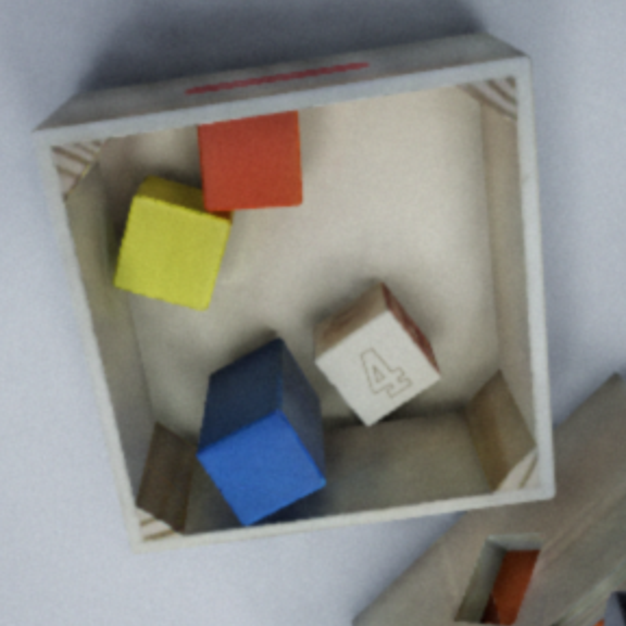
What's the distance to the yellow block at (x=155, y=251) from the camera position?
12.5 inches.

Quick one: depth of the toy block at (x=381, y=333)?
12.9 inches.

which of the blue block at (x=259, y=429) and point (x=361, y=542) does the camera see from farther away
Point (x=361, y=542).

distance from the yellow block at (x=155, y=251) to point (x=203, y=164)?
1.2 inches.

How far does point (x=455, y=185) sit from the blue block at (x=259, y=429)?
4.1 inches.

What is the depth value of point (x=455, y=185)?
13.4 inches.

